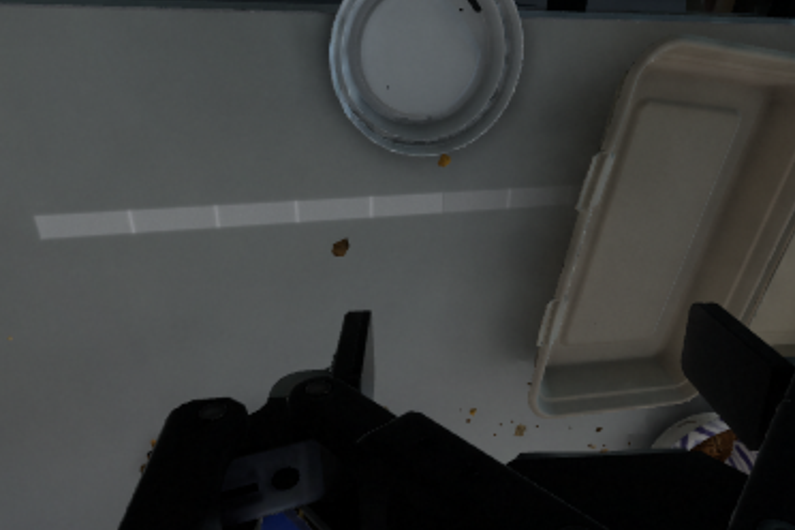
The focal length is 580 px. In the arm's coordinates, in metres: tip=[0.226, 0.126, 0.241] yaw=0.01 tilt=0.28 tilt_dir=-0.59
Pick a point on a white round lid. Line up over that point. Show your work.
White round lid: pixel (428, 71)
Spot straight below the gripper: (399, 150)
Gap right in the picture: about 0.015 m
Gap up in the picture: about 0.040 m
Picture right, in the arm's axes = (cos(yaw), sin(yaw)) = (cos(0.01), sin(0.01)) = (1.000, 0.010)
Picture up, in the arm's axes = (-sin(yaw), cos(yaw)) = (-0.010, 1.000)
Move = gap right * picture right + gap up * picture up = 0.015 * (1.000, 0.010) + 0.040 * (-0.010, 1.000) = (0.015, 0.040) m
Target = tip + move = (0.226, 0.126) + (0.015, 0.040) = (0.241, 0.166) m
Distance to move = sqrt(0.015^2 + 0.040^2) = 0.043 m
Lined up already (within 0.02 m)? 0.043 >= 0.02, so no
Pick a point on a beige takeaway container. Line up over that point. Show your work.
Beige takeaway container: pixel (729, 129)
Spot straight below the gripper: (399, 150)
Gap right in the picture: about 0.192 m
Gap up in the picture: about 0.000 m
Picture right, in the arm's axes = (cos(yaw), sin(yaw)) = (cos(0.01), sin(0.01)) = (1.000, 0.010)
Picture up, in the arm's axes = (-sin(yaw), cos(yaw)) = (-0.010, 1.000)
Move = gap right * picture right + gap up * picture up = 0.192 * (1.000, 0.010) + 0.000 * (-0.010, 1.000) = (0.192, 0.002) m
Target = tip + move = (0.226, 0.126) + (0.192, 0.002) = (0.418, 0.128) m
Distance to move = sqrt(0.192^2 + 0.002^2) = 0.192 m
Lined up already (within 0.02 m)? 0.192 >= 0.02, so no
